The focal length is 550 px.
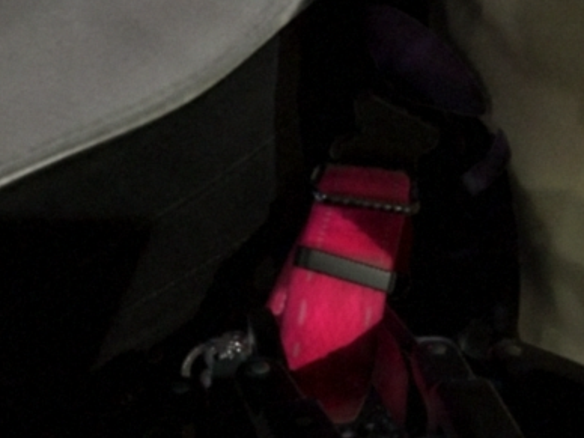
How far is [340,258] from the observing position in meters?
0.147

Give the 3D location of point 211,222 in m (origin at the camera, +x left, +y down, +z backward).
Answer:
(0.023, 0.001, -0.156)

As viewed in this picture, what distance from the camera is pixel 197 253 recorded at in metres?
0.163

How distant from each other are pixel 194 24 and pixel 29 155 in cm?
4.4

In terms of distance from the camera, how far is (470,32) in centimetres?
17.1

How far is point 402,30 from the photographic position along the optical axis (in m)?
0.167

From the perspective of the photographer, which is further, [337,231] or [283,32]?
[337,231]

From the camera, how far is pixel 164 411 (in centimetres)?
10.3

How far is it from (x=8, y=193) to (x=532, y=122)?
0.495 feet

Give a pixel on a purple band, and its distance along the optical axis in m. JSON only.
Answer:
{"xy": [404, 48], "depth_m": 0.167}

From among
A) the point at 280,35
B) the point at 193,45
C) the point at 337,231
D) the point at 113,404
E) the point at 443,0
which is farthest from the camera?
the point at 113,404

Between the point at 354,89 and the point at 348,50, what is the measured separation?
0.014 metres

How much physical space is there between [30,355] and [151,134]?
0.083 meters

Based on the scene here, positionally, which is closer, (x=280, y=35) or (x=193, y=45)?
(x=193, y=45)

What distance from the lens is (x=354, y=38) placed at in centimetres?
18.1

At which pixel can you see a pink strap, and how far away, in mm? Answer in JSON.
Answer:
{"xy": [322, 280], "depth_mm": 148}

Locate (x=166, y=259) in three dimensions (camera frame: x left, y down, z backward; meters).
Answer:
(0.036, 0.012, -0.155)

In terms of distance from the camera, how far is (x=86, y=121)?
107 millimetres

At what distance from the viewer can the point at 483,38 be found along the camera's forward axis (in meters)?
0.165
